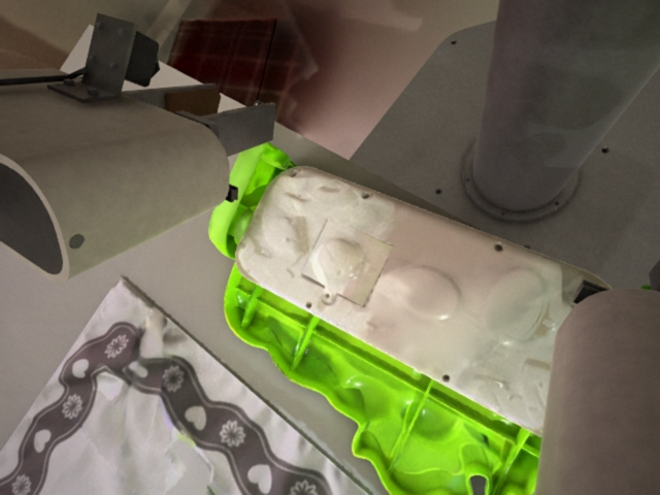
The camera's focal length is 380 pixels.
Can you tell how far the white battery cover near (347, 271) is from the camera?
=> 280 millimeters
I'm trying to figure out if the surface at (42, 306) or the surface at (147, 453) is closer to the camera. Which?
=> The surface at (147, 453)
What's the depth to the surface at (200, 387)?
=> 349 millimeters
